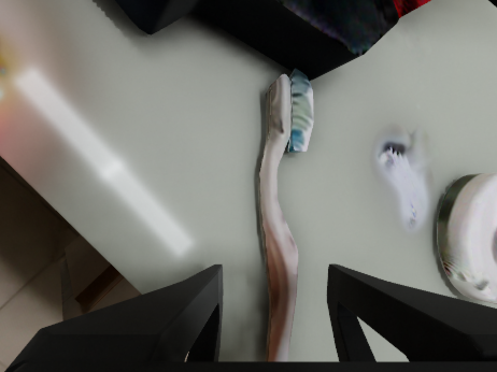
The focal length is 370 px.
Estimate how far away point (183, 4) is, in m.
0.122
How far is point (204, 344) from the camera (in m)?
0.105
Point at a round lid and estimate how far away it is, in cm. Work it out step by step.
Location: (491, 227)
Endpoints: (492, 173), (492, 302)
Apparent span = 302 − 173 = 129 px
Physical span ≈ 6.7 cm
Depth = focal length × physical span ÷ apparent span = 370 × 6.7 ÷ 129 = 19.2 cm
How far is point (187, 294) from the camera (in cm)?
7.7
